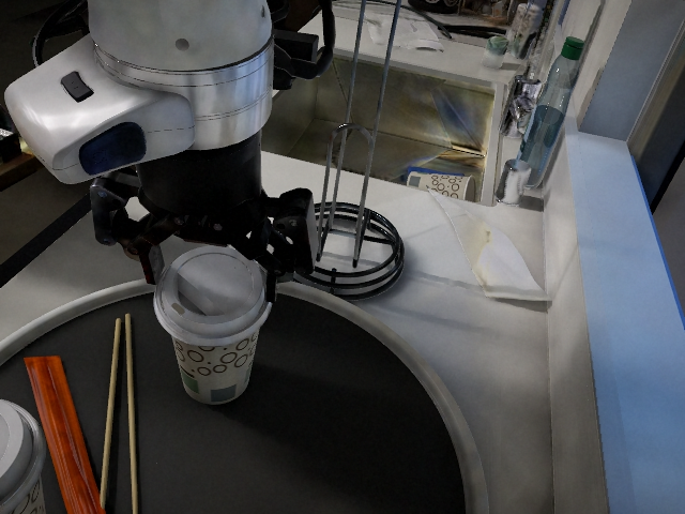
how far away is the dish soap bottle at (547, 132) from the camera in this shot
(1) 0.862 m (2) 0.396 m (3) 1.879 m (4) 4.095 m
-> (1) 0.862 m
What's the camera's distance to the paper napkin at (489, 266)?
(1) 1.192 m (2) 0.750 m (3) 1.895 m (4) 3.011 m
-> (2) 0.750 m
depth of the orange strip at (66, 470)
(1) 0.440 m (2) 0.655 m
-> (1) 0.440 m
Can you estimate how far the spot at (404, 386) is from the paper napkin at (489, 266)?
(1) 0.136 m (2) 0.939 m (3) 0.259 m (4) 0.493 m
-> (3) 0.259 m
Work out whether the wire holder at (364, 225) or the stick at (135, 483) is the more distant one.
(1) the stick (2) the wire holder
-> (2) the wire holder
